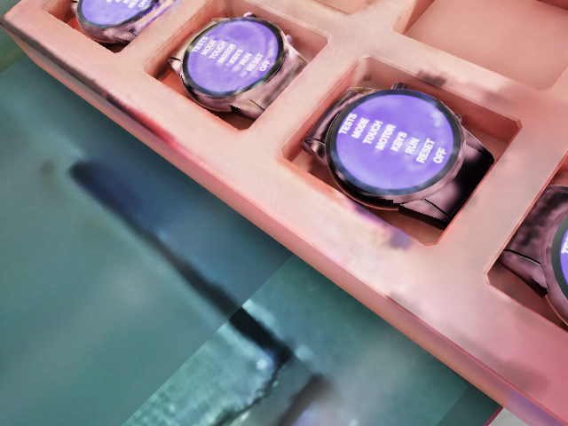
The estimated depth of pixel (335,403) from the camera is 13.0 cm.
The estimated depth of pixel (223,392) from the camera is 13.7 cm.
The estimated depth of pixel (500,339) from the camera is 10.6 cm.
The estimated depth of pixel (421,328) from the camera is 11.6 cm.
